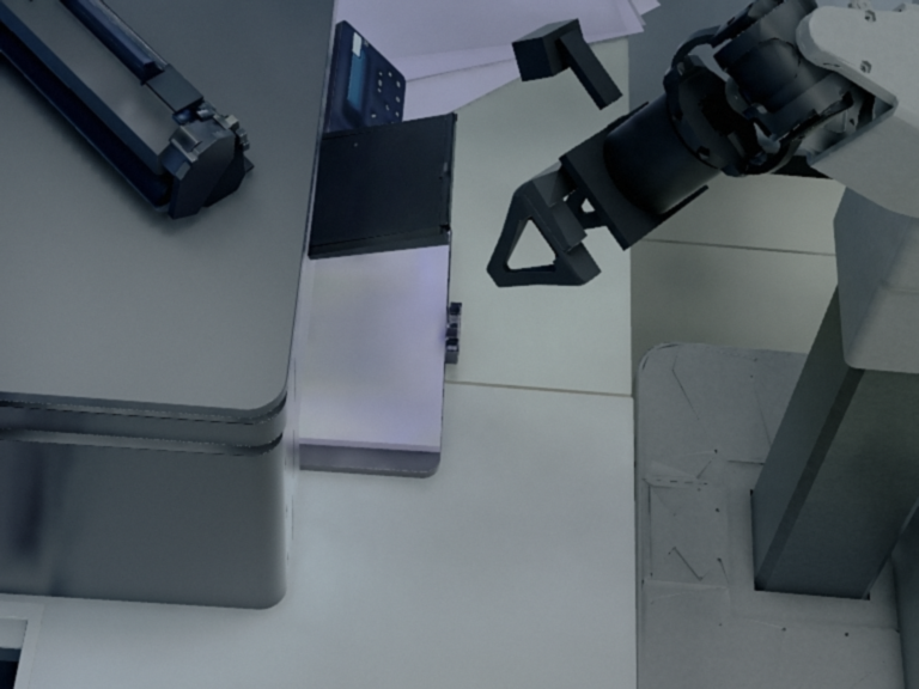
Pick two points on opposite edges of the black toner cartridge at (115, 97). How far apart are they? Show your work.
True span ≈ 7.1 cm
Edges: (80, 132), (159, 55)
Span in pixels = √((159 − 80)² + (132 − 55)²) = 110 px
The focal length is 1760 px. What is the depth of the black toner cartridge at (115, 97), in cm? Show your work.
Depth = focal length × true span ÷ span in pixels = 1760 × 7.1 ÷ 110 = 113.6 cm
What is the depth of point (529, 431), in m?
1.34
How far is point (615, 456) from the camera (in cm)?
133.1
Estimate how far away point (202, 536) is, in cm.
115.1
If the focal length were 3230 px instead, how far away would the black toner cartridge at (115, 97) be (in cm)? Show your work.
Depth = focal length × true span ÷ span in pixels = 3230 × 7.1 ÷ 110 = 208.5 cm
